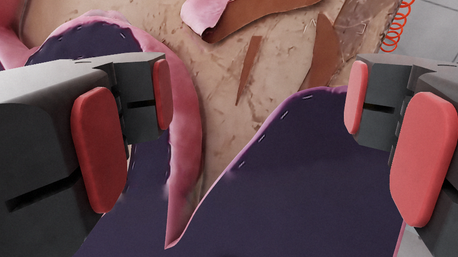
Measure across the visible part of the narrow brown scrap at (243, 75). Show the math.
Real span ~ 9.9 cm
Edge pixels: (236, 99), (257, 35)
Apparent span = sqrt((257 - 236)**2 + (99 - 35)**2) = 67 px
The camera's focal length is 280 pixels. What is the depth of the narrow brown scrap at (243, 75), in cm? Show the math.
Distance from the camera = focal length * real span / apparent span = 280 * 9.9 / 67 = 41.4 cm
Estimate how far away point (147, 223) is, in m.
0.41
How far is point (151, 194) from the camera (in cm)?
40.6
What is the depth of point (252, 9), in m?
0.41
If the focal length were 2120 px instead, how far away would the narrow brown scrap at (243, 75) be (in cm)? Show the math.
Distance from the camera = focal length * real span / apparent span = 2120 * 9.9 / 67 = 313.3 cm
